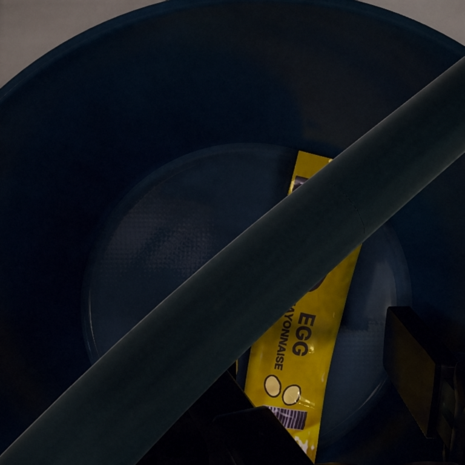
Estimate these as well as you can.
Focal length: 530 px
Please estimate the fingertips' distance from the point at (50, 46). Approximately 0.128 metres.
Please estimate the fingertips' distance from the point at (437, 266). Approximately 0.047 metres.
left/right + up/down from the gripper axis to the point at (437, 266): Right by 0.043 metres, up by 0.019 metres.
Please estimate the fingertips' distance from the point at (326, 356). Approximately 0.017 metres.
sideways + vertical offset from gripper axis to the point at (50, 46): Left by 0.085 metres, up by 0.089 metres.
